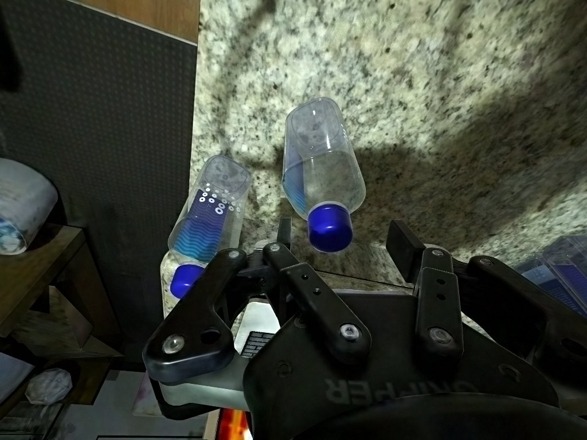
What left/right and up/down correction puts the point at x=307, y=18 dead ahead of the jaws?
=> 0.019 m left / 0.144 m up
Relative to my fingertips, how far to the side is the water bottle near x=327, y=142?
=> 0.004 m left
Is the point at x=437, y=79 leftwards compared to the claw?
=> No
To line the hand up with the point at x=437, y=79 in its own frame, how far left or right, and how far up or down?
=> 0.118 m right / 0.096 m up
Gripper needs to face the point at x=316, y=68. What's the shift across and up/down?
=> 0.008 m left / 0.106 m up
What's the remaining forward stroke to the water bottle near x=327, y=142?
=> About 0.054 m
